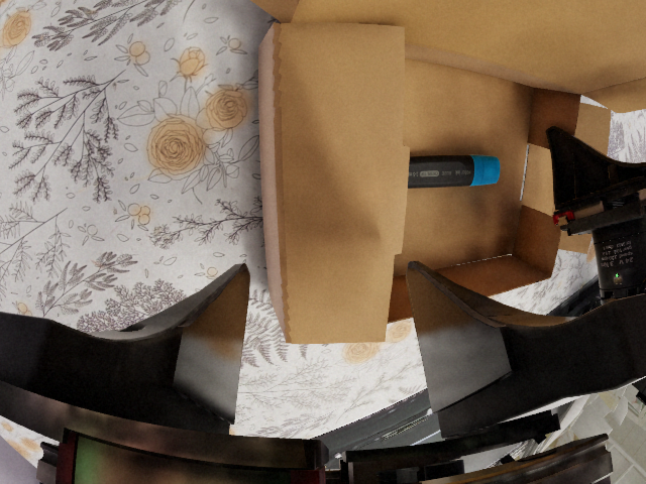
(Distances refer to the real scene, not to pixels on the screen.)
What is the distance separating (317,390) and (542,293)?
1.065 ft

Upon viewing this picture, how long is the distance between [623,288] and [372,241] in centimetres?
19.4

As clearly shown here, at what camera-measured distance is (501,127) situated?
26.1 centimetres

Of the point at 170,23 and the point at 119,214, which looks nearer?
the point at 170,23

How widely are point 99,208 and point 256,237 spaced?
0.381ft

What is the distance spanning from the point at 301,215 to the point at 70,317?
21.1 centimetres

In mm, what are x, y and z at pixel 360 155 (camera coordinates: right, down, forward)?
(18, -41, 154)

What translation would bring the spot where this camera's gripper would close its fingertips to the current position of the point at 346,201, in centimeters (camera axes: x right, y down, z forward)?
(0.9, -2.8, 1.9)

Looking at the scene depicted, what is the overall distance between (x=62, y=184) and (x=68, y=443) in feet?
0.724

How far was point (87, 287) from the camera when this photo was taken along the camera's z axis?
0.205 m

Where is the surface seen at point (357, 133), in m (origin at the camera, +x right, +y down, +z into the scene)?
(0.016, -0.051, 0.150)

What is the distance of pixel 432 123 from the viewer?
0.239 metres

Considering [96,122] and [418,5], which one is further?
[96,122]

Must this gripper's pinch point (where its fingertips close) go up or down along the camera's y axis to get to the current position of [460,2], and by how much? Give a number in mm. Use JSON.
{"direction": "up", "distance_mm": 113}

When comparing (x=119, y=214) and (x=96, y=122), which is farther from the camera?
(x=119, y=214)

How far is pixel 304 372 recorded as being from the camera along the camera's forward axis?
11.58 inches

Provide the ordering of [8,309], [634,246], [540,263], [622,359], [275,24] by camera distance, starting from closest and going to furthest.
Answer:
[622,359]
[275,24]
[634,246]
[8,309]
[540,263]

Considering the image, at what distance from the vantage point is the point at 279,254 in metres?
0.179

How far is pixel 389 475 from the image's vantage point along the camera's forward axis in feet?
0.275

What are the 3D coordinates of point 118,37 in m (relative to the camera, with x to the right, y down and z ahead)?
(-0.131, -0.131, 0.154)

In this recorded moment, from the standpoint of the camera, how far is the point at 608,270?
0.181 m

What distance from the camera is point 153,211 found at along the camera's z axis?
0.667ft

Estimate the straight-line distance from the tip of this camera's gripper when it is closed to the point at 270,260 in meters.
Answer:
0.086

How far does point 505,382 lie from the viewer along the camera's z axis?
0.065 m

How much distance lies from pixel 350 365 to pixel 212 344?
237 mm

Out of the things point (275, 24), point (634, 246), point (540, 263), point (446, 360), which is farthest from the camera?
point (540, 263)

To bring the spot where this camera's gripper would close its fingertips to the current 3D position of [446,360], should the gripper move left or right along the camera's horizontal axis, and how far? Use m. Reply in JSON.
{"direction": "right", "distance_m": 0.039}
